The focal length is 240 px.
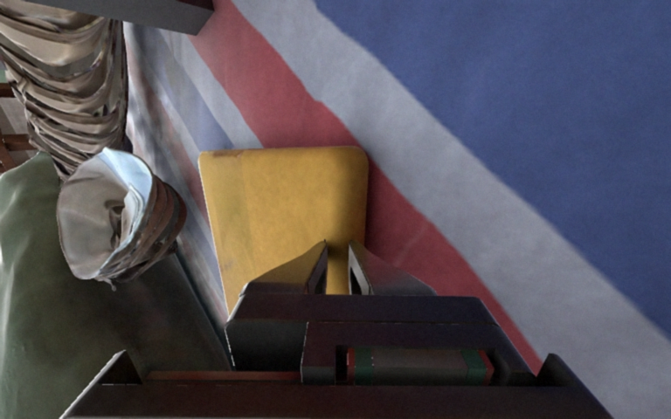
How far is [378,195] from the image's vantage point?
0.467ft

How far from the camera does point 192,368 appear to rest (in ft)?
1.333

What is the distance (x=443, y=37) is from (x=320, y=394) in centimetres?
12.6

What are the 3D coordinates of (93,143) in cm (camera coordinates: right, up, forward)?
(-38.2, 10.4, 38.4)

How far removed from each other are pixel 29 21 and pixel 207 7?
0.210 m

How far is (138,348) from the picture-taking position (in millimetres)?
377

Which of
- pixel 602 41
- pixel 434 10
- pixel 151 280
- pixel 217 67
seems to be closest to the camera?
pixel 602 41

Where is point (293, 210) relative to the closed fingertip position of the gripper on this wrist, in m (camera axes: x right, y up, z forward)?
(-0.030, 0.023, 0.015)

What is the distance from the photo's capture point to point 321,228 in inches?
5.69

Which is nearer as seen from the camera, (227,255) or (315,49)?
(315,49)

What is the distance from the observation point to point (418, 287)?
72 mm

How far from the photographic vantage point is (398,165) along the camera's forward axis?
0.419ft

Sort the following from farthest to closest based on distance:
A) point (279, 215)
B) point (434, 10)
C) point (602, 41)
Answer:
point (279, 215) > point (434, 10) > point (602, 41)

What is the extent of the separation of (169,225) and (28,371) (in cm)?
24.8

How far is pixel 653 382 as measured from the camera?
82 millimetres

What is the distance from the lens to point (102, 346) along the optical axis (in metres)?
0.359

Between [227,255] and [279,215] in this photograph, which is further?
[227,255]

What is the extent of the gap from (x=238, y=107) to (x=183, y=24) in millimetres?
88

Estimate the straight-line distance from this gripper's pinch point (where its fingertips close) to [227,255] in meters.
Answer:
0.186

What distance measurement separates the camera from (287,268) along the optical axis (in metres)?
0.088

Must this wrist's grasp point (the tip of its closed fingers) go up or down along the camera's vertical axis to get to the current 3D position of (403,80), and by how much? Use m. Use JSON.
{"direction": "up", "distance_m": 0.085}

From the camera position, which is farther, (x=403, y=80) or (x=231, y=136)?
(x=231, y=136)

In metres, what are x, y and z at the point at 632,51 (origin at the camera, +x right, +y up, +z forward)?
(0.083, 0.044, 0.068)

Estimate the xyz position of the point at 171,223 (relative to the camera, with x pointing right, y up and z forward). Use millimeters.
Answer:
(-279, -25, 415)

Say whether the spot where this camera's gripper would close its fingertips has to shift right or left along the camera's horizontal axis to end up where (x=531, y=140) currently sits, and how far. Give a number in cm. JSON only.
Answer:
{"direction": "right", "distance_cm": 6.9}

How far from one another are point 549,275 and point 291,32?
0.617ft

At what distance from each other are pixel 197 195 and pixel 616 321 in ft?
1.456
